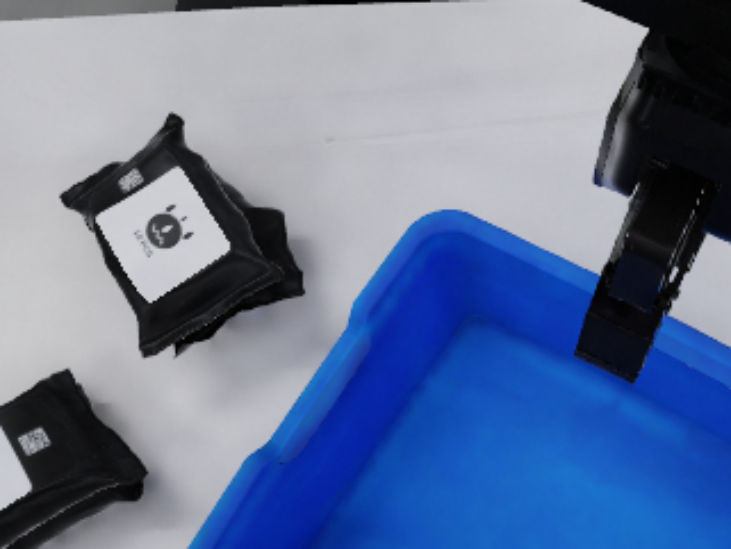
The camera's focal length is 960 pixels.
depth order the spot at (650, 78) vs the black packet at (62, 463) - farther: black packet at (62, 463)
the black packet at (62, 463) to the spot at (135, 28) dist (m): 0.326
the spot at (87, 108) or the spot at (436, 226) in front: spot at (436, 226)
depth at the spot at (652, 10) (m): 0.257
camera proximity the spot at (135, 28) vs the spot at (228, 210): spot at (228, 210)
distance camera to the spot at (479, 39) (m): 0.634
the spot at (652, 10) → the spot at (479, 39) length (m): 0.386
